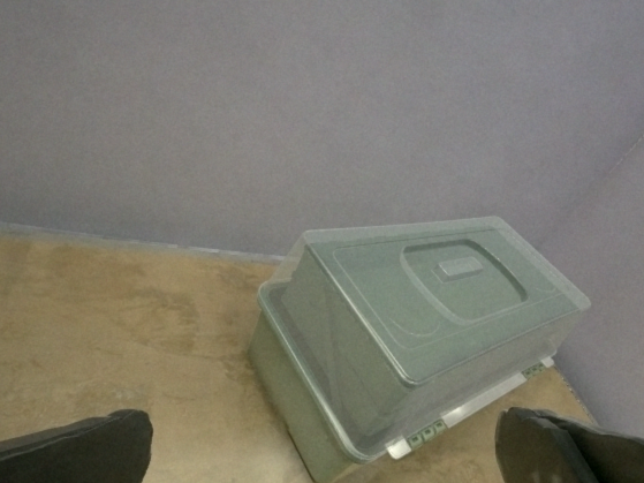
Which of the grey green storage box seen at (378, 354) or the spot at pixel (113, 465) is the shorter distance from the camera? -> spot at pixel (113, 465)
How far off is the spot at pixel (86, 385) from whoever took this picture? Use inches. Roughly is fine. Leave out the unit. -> 17
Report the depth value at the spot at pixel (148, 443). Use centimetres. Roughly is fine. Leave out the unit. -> 9
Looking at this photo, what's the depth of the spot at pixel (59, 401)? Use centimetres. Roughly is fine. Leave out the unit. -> 42
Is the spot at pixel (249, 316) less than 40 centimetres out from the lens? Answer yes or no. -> No.
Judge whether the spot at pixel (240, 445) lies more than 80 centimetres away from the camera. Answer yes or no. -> No.
